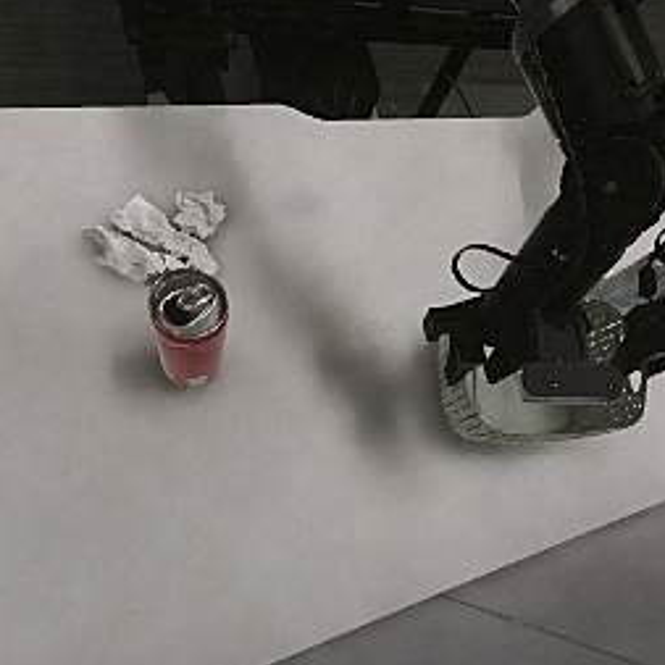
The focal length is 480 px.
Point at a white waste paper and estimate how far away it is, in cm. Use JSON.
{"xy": [116, 256], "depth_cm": 46.3}
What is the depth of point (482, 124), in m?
0.68
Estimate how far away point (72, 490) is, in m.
0.42
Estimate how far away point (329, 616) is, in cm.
45.9
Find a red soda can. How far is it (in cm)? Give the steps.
Location: (182, 306)
Edges: (153, 328), (226, 328)
Apparent size = 226 − 153 = 73 px
Real size ≈ 5.1 cm
Distance from the camera = focal length × real size ÷ apparent size = 480 × 5.1 ÷ 73 = 33.5 cm
